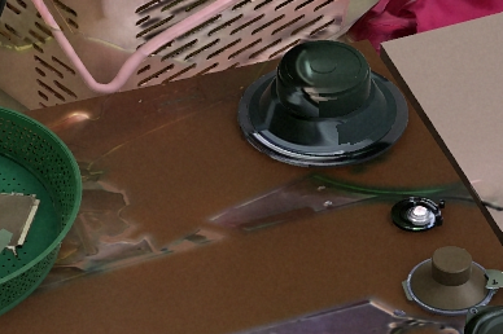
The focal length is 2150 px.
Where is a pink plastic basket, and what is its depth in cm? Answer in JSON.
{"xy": [99, 34], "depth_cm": 210.9}
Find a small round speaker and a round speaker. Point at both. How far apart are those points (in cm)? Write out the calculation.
Small round speaker: pixel (460, 276), depth ≈ 176.5 cm
Round speaker: pixel (328, 111), depth ≈ 192.2 cm
Difference in the image plane ≈ 17.2 cm
Depth difference = 192.2 − 176.5 = 15.7 cm
Total distance = √(difference in the image plane² + depth difference²) = √(17.2² + 15.7²) = 23.3 cm
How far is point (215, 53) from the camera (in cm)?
228.0
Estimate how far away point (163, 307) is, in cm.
179.8
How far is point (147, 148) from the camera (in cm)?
195.8
